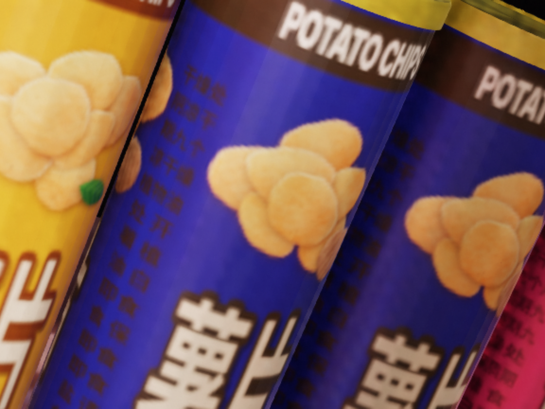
Q: Tell me how far into the scene the spot at <418, 359> sits, measured from the camera. Measure in mm. Return JSON.
A: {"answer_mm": 472}
Q: What is the Euclidean distance between the spot at <196, 52> and the spot at <210, 361>? Measure in mm. Return JSON.
A: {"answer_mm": 88}
Q: Report the depth value at the spot at <457, 184>. Measure in mm. Return JSON.
A: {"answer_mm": 455}
Q: How far away from the viewer does the spot at <503, 108> sit? Measure in mm. Return JSON.
A: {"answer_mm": 449}
Q: Depth of the spot at <196, 52> from the viewer? Measure in mm. Return JSON.
A: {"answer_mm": 421}
Q: Give me the depth of the spot at <425, 143>. Measure in mm. Return JSON.
A: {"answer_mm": 456}
Q: Tell me how far into the scene the spot at <222, 323> sits, measured from the camera. Measure in mm. Return JSON.
A: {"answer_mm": 430}
Q: The spot at <457, 184> is how far from the spot at <425, 143>? Measure in mm. Return JSON.
A: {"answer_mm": 15}
